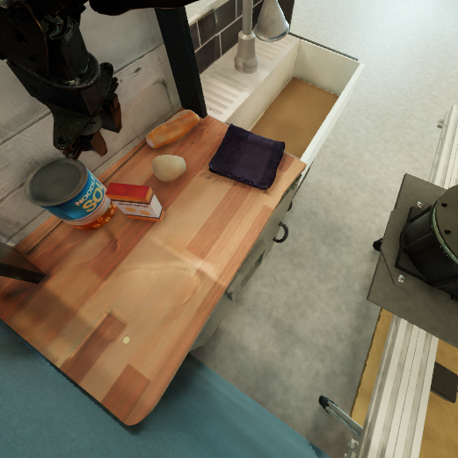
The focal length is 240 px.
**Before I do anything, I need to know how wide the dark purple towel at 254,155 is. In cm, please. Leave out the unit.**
10.5

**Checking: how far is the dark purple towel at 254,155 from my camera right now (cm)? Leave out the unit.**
40.7

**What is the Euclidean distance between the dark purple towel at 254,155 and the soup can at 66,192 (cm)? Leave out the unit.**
25.7

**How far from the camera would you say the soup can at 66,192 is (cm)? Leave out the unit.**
27.2

